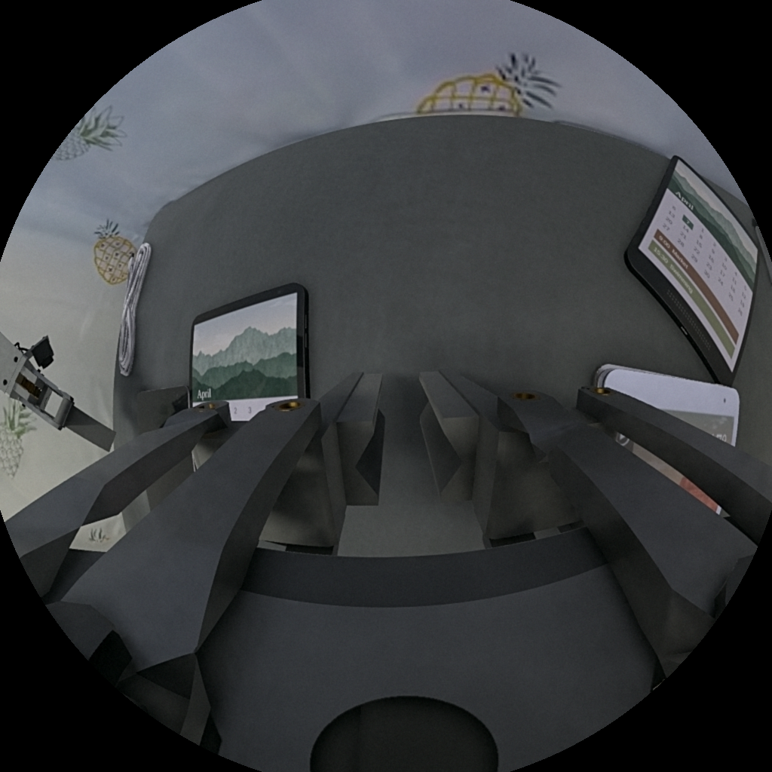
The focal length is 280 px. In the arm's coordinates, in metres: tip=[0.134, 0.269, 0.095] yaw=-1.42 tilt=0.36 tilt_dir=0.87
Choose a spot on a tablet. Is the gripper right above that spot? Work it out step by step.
Tablet: pixel (675, 271)
Where the gripper would land: (422, 398)
Gap right in the image ~ 0.189 m
Gap up in the image ~ 0.075 m
Image right, in the arm's axes = (cos(yaw), sin(yaw)) = (cos(-1.42), sin(-1.42)) = (0.150, -0.989)
Image up, in the arm's axes = (-sin(yaw), cos(yaw)) = (0.989, 0.150)
Move = gap right * image right + gap up * image up = 0.189 * (0.150, -0.989) + 0.075 * (0.989, 0.150) = (0.103, -0.176) m
Target = tip + move = (0.134, 0.269) + (0.103, -0.176) = (0.237, 0.093) m
Distance to move = sqrt(0.103**2 + (-0.176)**2) = 0.204 m
Lined up (within 0.02 m)? 0.204 >= 0.02, so no
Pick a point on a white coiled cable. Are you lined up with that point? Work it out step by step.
White coiled cable: pixel (129, 323)
Where the gripper would land: (422, 398)
Gap right in the image ~ -0.374 m
Gap up in the image ~ 0.113 m
Image right, in the arm's axes = (cos(yaw), sin(yaw)) = (cos(-1.42), sin(-1.42)) = (0.150, -0.989)
Image up, in the arm's axes = (-sin(yaw), cos(yaw)) = (0.989, 0.150)
Move = gap right * image right + gap up * image up = -0.374 * (0.150, -0.989) + 0.113 * (0.989, 0.150) = (0.056, 0.387) m
Target = tip + move = (0.134, 0.269) + (0.056, 0.387) = (0.190, 0.656) m
Distance to move = sqrt(0.056**2 + 0.387**2) = 0.391 m
Lined up (within 0.02 m)? 0.391 >= 0.02, so no
